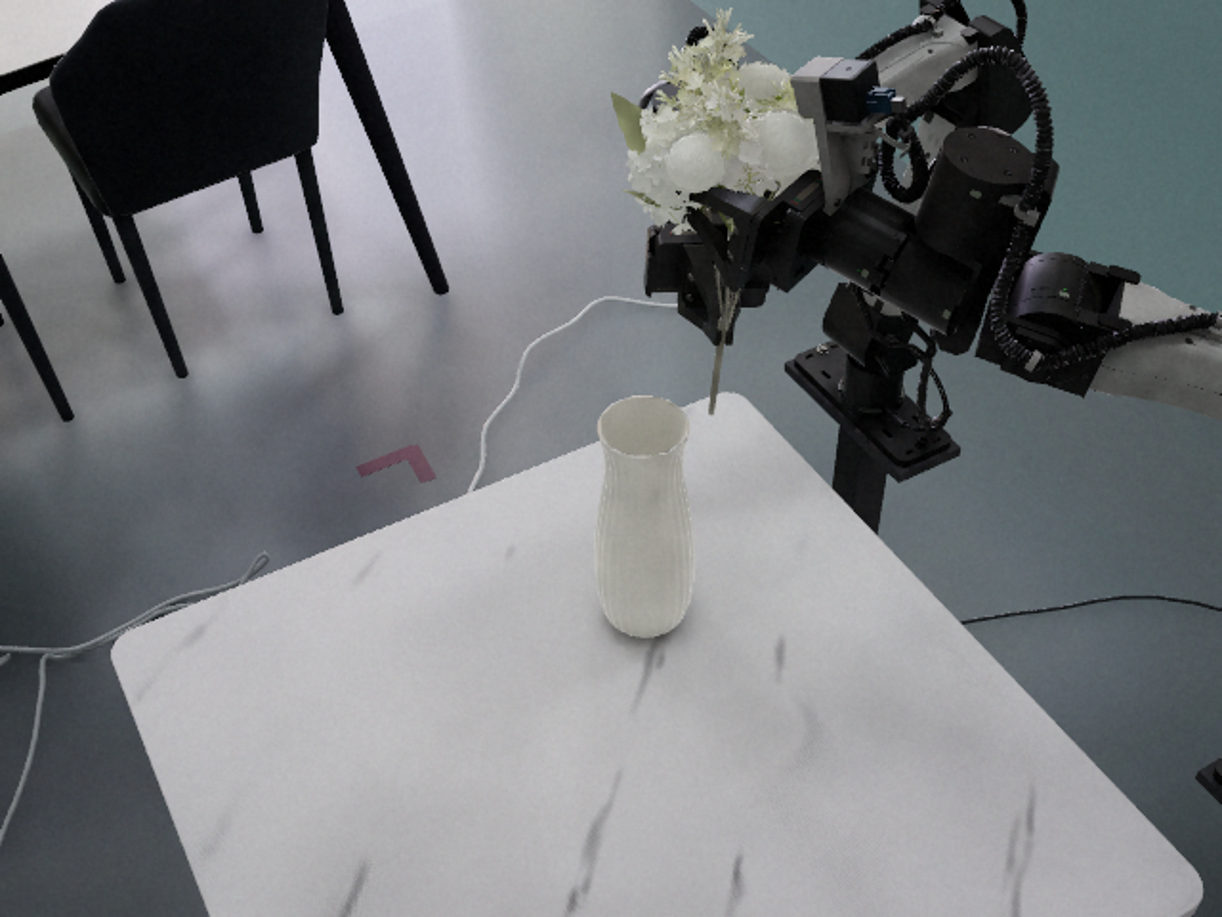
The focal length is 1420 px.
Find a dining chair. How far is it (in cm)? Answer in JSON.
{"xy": [105, 98], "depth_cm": 219.1}
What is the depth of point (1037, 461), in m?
2.514
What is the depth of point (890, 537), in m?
2.399
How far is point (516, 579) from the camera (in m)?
1.388
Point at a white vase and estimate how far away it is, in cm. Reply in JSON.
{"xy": [632, 600], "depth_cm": 128.3}
